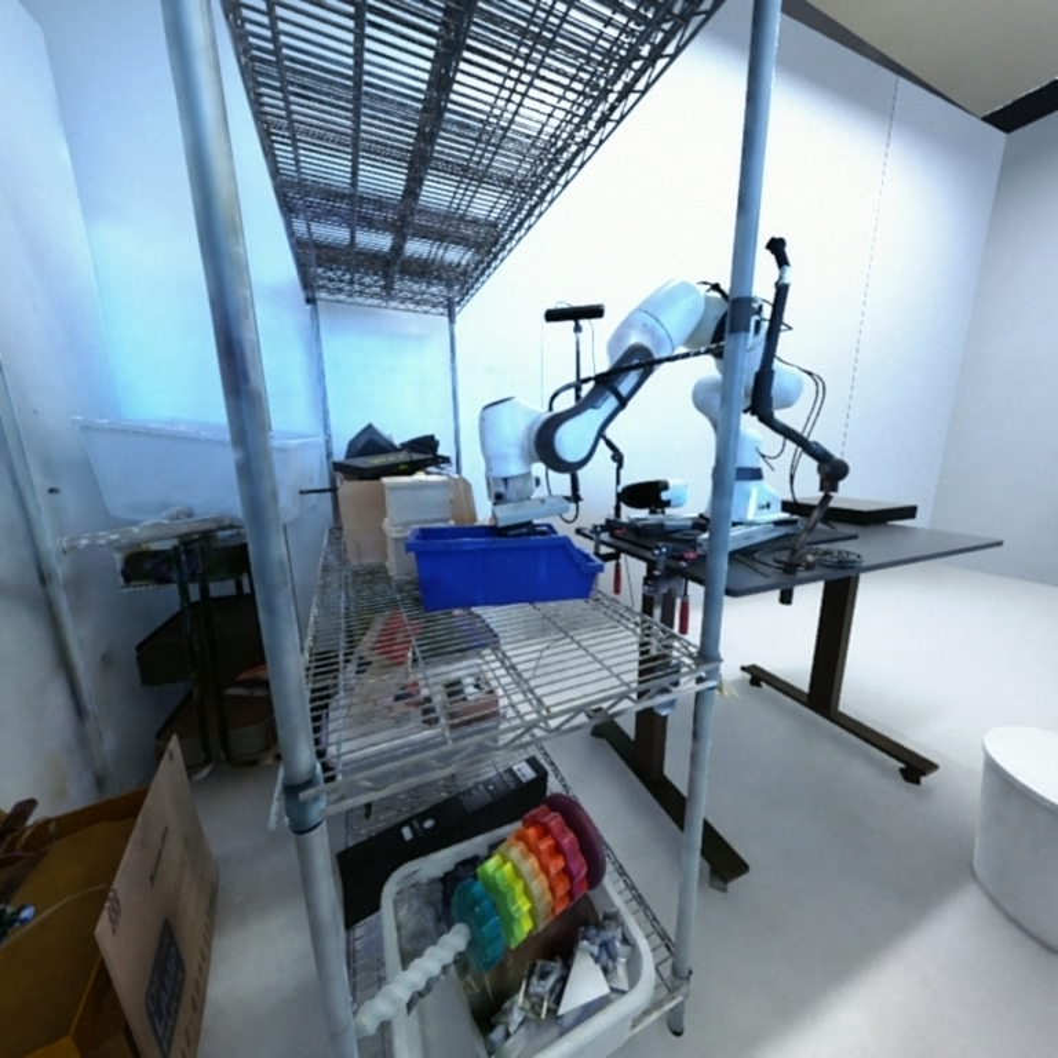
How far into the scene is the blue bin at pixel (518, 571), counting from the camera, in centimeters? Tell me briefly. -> 73.3 cm, roughly.
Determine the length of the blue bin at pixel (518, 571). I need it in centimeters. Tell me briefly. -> 35.0 cm or so.
